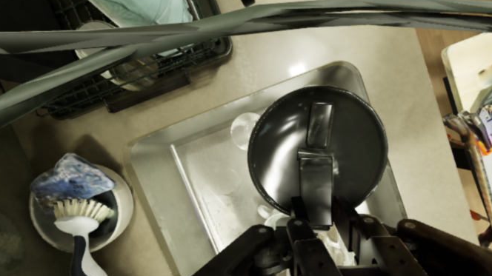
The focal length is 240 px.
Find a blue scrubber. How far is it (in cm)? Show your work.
Pixel: (62, 184)
Edge pixels: (33, 194), (98, 168)
Apparent size = sqrt((98 - 33)^2 + (194 - 168)^2) = 70 px
Real size: about 9.5 cm
Distance from the camera = focal length * real size / apparent size = 240 * 9.5 / 70 = 32.6 cm
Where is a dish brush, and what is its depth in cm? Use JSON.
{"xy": [81, 274], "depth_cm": 32.0}
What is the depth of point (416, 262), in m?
0.082
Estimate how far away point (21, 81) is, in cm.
29.7
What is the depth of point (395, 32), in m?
0.343
